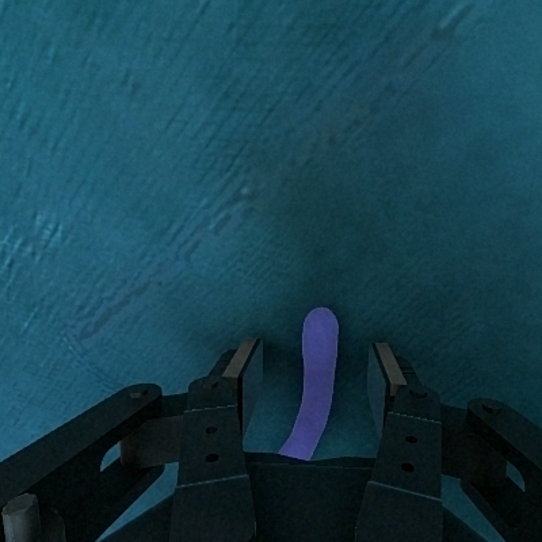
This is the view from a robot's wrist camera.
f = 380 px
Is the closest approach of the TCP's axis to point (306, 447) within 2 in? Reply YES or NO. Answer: YES
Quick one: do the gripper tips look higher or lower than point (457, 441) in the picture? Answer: higher
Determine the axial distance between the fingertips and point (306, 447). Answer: 0.2 in
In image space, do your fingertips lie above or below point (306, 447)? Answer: above
